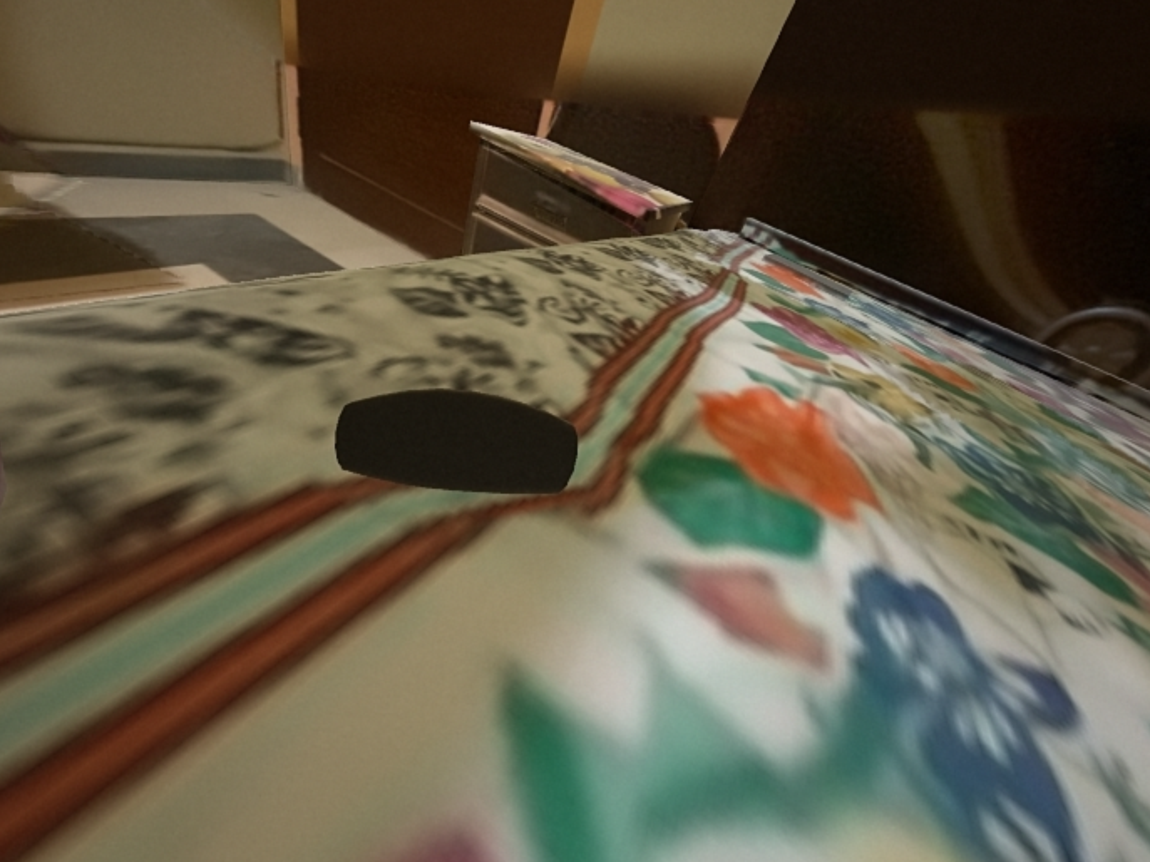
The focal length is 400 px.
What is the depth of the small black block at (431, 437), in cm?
11.2
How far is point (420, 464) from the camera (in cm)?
10.8
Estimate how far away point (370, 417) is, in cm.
10.9
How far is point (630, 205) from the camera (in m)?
0.694
